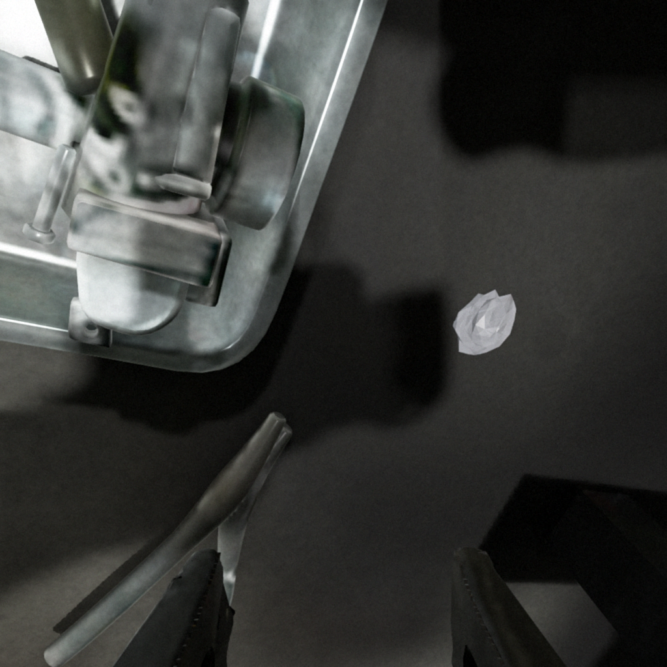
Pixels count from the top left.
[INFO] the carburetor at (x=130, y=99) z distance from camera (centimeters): 14
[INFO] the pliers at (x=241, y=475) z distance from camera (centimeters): 26
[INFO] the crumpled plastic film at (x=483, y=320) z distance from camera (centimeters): 25
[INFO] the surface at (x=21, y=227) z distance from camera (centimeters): 20
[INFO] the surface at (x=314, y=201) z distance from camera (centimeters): 19
